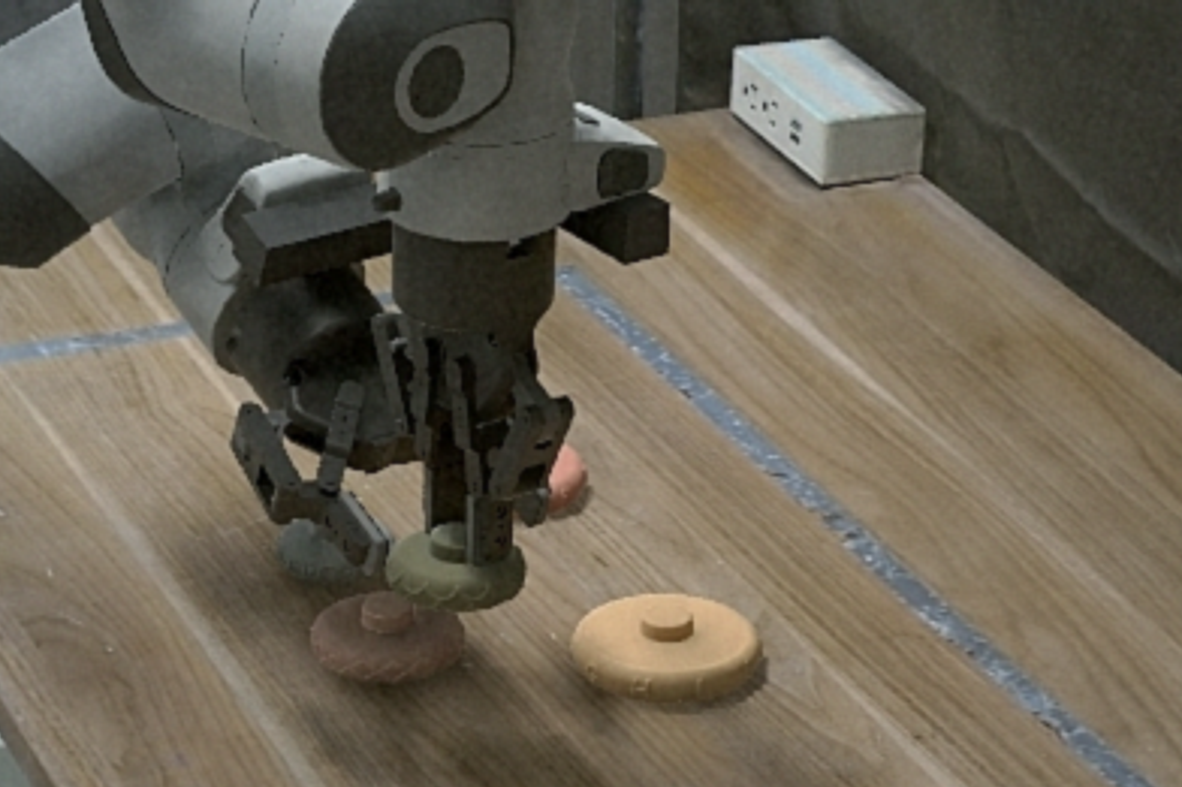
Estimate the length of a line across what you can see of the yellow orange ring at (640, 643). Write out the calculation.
Real size: about 9.5 cm
Edges: (569, 648), (762, 648)
Size in pixels = 762 - 569 = 193 px
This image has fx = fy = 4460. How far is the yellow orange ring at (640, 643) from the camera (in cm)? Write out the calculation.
Depth = focal length * real size / size in pixels = 4460 * 9.5 / 193 = 219.5 cm
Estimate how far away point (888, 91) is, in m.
2.81
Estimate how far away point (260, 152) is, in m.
2.18
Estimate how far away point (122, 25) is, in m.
1.93
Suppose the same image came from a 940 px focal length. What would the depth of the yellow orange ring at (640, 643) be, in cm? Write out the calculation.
Depth = focal length * real size / size in pixels = 940 * 9.5 / 193 = 46.3 cm
